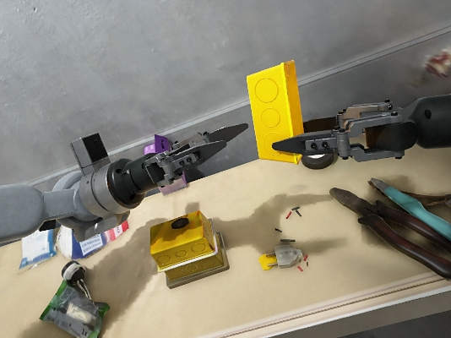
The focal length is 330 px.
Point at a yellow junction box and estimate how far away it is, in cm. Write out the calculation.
Position in the image: (269, 110)
Endpoints: (270, 68), (282, 162)
Size in pixels = sqrt((282 - 270)^2 + (162 - 68)^2) = 95 px
Physical size: about 9.8 cm
Depth = focal length * physical size / size in pixels = 330 * 9.8 / 95 = 34.0 cm
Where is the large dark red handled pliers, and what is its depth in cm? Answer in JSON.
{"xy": [354, 204], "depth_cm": 55.9}
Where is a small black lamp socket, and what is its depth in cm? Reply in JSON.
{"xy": [75, 275], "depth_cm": 63.5}
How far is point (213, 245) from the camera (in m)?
0.537
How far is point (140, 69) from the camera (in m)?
0.627
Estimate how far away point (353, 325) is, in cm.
48.9
